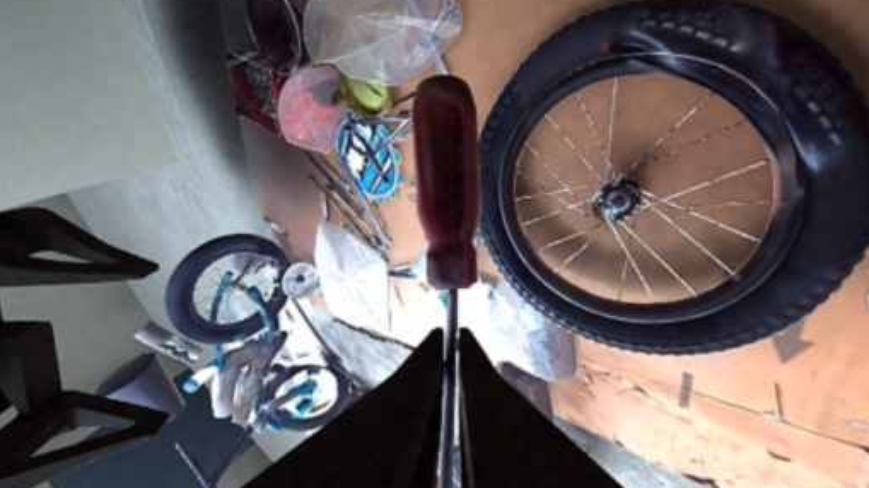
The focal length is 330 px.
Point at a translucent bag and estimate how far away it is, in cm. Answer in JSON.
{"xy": [431, 21], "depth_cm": 47.9}
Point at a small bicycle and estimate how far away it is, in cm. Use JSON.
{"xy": [279, 418], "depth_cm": 128.7}
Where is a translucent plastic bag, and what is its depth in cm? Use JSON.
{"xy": [361, 296], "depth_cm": 91.9}
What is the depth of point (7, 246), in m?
0.16
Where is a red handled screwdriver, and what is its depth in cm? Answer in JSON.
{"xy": [449, 176], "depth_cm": 10.6}
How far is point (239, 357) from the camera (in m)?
1.17
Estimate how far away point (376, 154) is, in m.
0.69
